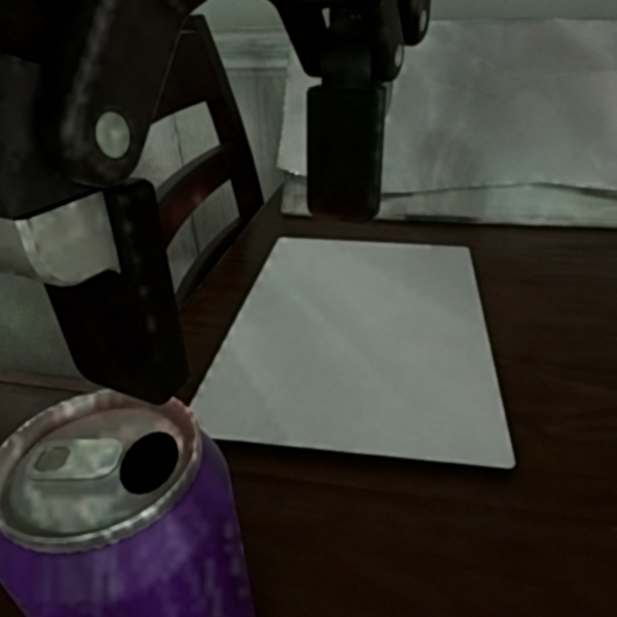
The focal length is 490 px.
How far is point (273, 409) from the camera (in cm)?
31.6
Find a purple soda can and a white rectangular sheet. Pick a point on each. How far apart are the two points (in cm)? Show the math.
Purple soda can: at (134, 480), depth ~ 12.9 cm
White rectangular sheet: at (371, 384), depth ~ 33.5 cm
Offset in the image plane ~ 8.4 cm
Depth offset = 33.5 - 12.9 = 20.6 cm
Distance = sqrt(offset in the image plane**2 + depth offset**2) = sqrt(8.4**2 + 20.6**2) = 22.2 cm
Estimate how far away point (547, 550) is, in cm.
24.4
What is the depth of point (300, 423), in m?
0.305
